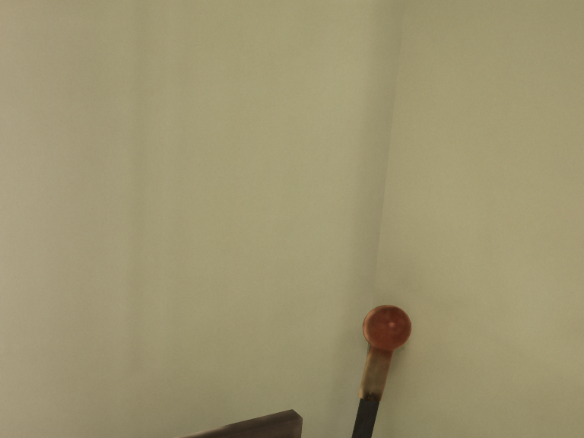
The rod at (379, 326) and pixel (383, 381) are 60 millimeters apart.
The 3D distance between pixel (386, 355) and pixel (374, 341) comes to 22 millimeters.
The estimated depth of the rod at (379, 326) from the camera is 837 millimeters.
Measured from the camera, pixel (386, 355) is 851 millimeters away.
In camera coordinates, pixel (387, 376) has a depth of 862 millimeters.
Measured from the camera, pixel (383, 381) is 857 millimeters away.
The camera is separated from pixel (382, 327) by 836 millimeters.
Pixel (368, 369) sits 856 millimeters from the camera.
